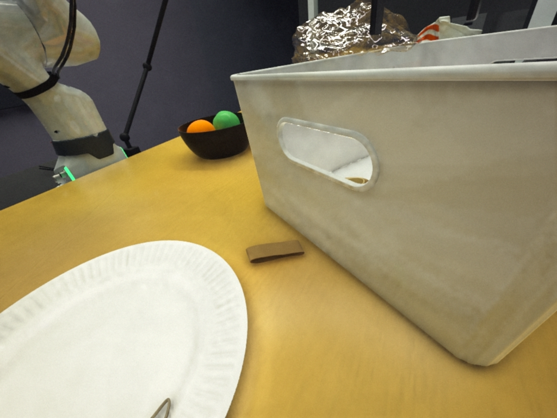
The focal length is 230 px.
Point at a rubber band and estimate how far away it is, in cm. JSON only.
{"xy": [293, 247], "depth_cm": 23.6}
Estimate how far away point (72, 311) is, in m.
0.211
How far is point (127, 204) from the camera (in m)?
0.381
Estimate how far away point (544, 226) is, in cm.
8.2
